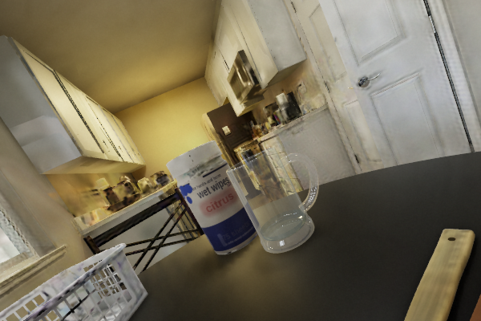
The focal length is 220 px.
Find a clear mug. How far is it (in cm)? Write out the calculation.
Position in the image: (277, 223)
Edge pixels: (262, 151), (306, 240)
Apparent span = √((306 - 262)² + (240 - 151)²) = 99 px
Real span ≈ 15.0 cm
Depth = focal length × real span / apparent span = 220 × 15.0 / 99 = 33.3 cm
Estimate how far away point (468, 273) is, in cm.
17.5
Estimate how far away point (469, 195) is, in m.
0.255
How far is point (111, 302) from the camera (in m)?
0.449
